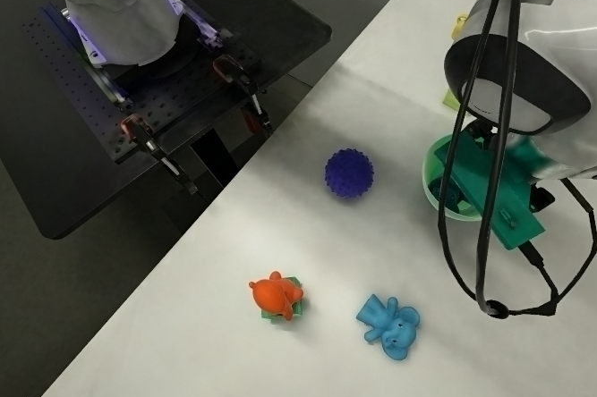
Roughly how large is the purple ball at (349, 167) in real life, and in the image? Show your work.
Physical size ~ 8.0 cm
Endpoints: (349, 149), (349, 197)
Size in the image = 197 - 149 = 48 px
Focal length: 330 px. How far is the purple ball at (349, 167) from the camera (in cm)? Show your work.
Distance from the camera = focal length * physical size / size in the image = 330 * 8.0 / 48 = 55.0 cm
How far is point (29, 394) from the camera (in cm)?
118.6
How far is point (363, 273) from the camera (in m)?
0.54
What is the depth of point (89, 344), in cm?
52.9
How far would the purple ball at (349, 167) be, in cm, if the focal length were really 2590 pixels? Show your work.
Distance from the camera = focal length * physical size / size in the image = 2590 * 8.0 / 48 = 431.7 cm
